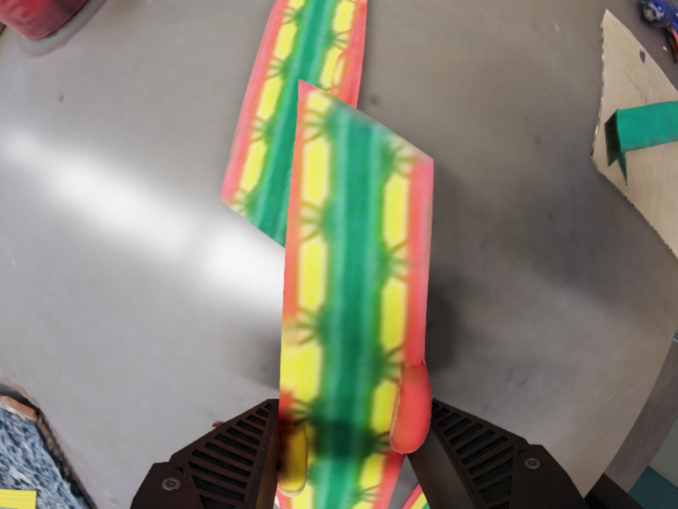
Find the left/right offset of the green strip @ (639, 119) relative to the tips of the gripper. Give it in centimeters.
Right: 22.4 cm

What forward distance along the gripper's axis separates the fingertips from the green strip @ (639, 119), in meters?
0.036 m

